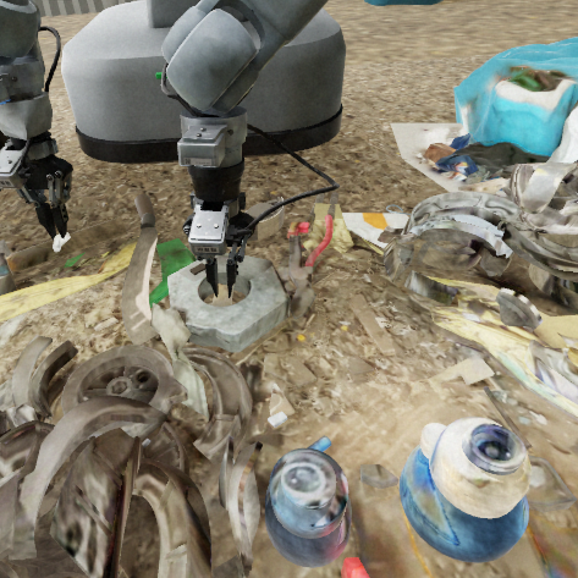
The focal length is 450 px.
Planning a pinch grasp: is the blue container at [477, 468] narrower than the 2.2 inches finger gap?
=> No
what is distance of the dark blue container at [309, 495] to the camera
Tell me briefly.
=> Measured from the camera, the dark blue container at [309, 495] is 13.5 inches away.
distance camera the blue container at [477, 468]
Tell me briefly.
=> The z-distance from the camera to the blue container at [477, 468] is 13.6 inches.
